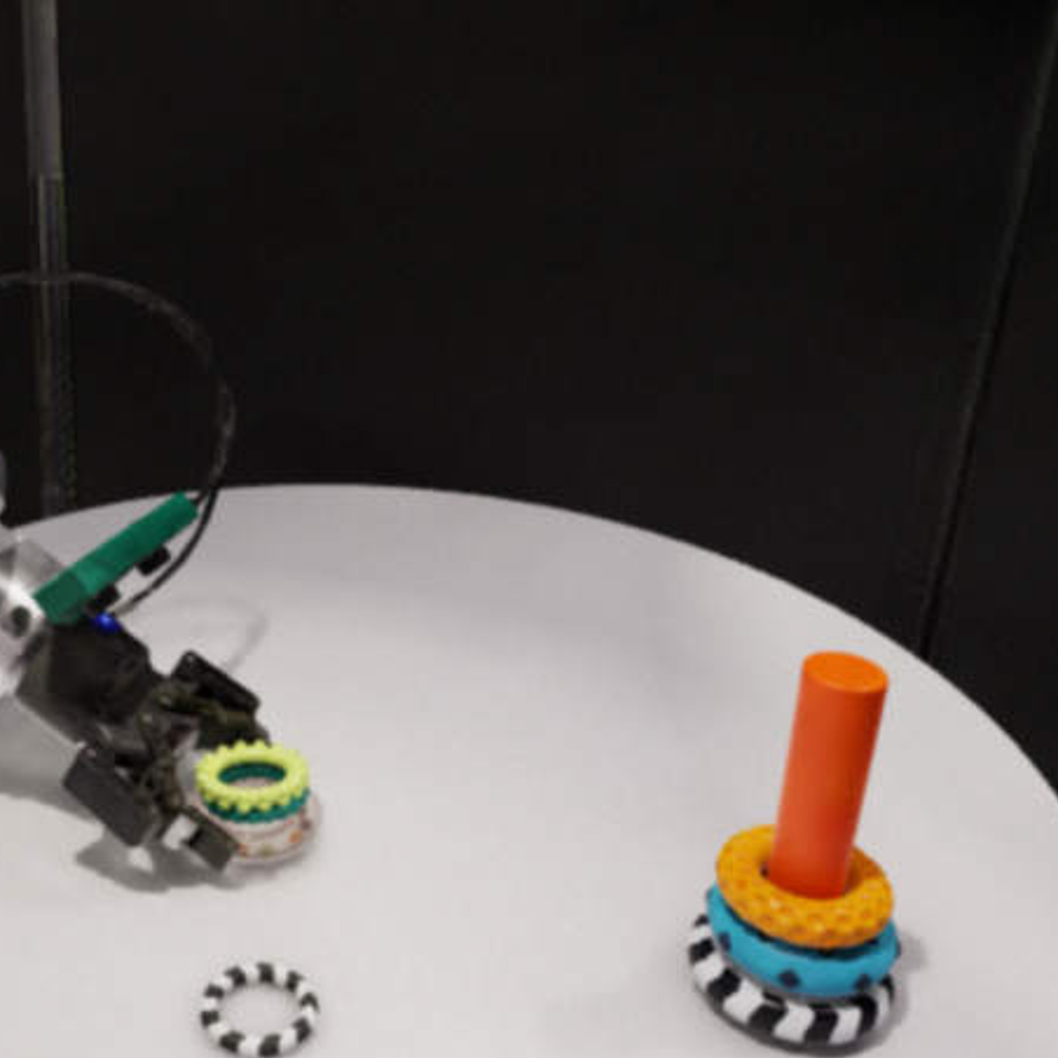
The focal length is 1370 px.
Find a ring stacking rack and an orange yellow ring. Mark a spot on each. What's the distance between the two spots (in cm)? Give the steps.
Ring stacking rack: pixel (829, 771), depth ≈ 67.0 cm
Orange yellow ring: pixel (754, 900), depth ≈ 69.4 cm
Gap across the image ≈ 7.6 cm
Depth gap = 69.4 - 67.0 = 2.4 cm
Total distance = sqrt(gap across the image^2 + depth gap^2) = sqrt(7.6^2 + 2.4^2) = 8.0 cm
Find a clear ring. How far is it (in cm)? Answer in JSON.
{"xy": [260, 836], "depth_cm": 78.6}
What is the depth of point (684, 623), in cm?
111.7
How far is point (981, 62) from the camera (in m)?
2.030
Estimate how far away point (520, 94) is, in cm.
178.7
